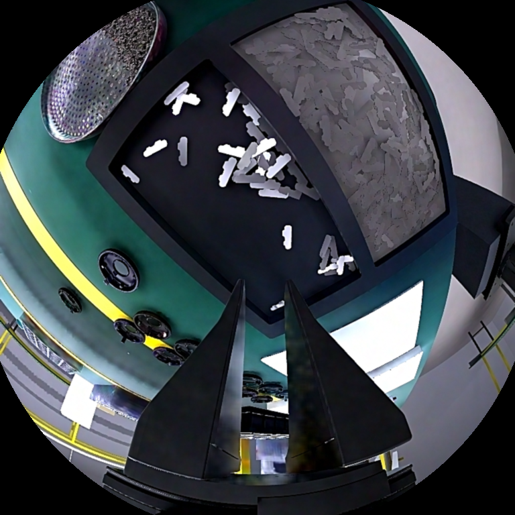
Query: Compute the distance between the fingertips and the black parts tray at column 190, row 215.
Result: The fingertips are 63 millimetres from the black parts tray at column 190, row 215.
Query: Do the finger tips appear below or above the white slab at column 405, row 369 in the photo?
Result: The finger tips appear above the white slab at column 405, row 369 in the photo.
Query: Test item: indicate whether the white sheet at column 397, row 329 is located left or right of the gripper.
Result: It's right for the white sheet at column 397, row 329.
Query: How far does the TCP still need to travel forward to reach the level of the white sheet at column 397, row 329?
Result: 50 millimetres ahead.
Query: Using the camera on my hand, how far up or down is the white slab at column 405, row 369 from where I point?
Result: Moving 263 millimetres down aligns it.
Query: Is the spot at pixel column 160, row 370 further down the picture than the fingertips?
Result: Yes.
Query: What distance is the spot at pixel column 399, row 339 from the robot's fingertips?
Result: 251 millimetres.
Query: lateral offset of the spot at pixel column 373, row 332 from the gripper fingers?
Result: Something like 134 millimetres right.
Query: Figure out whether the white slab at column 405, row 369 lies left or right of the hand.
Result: Right.
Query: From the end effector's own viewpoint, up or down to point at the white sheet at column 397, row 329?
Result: Go down to aim at the white sheet at column 397, row 329.
